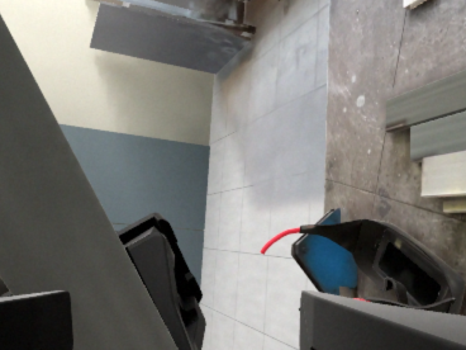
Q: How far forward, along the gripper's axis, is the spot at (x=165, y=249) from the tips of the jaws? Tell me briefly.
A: Estimated 13.5 cm.
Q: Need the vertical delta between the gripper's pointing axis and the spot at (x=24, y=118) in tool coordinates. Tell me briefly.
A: Around 4.1 cm up, I think.
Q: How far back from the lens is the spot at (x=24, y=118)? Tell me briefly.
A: 14.3 cm, roughly.
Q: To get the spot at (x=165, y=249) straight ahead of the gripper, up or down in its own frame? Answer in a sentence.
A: Move the gripper down.
